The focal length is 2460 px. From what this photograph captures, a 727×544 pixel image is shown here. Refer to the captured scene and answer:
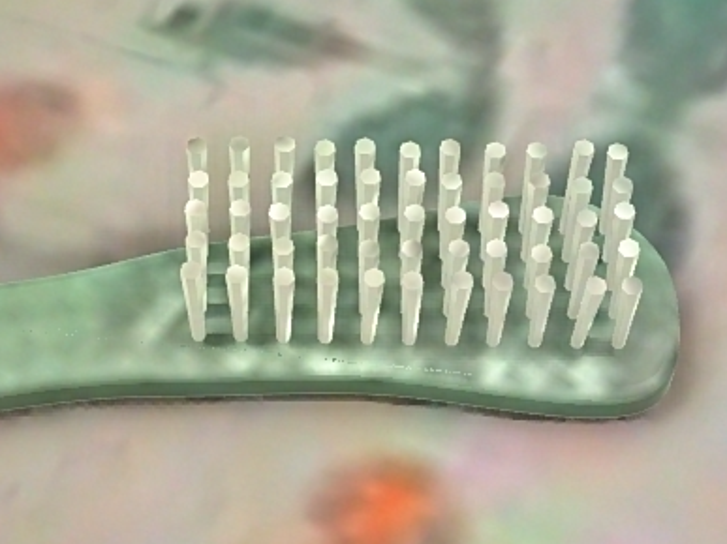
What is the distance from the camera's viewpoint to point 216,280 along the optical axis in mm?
331

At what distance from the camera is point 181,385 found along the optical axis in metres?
0.325

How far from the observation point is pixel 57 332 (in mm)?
326

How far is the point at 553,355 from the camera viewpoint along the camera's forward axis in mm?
326

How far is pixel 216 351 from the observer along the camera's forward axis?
325 mm

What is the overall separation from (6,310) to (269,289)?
0.115 ft

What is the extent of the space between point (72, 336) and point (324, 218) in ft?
0.126

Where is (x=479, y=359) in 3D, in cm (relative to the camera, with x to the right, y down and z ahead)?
(1.5, 1.2, 32.6)

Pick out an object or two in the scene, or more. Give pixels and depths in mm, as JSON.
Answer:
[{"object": "light green brush", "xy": [459, 306], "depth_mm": 316}]

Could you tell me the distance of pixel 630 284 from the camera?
31.1 centimetres

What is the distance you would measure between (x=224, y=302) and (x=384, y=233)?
0.079 ft

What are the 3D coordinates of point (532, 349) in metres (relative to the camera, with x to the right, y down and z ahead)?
(0.022, 0.010, 0.327)

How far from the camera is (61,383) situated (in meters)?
0.323

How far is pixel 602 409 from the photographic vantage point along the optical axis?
1.069 ft

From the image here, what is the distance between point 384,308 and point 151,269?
3.2 centimetres
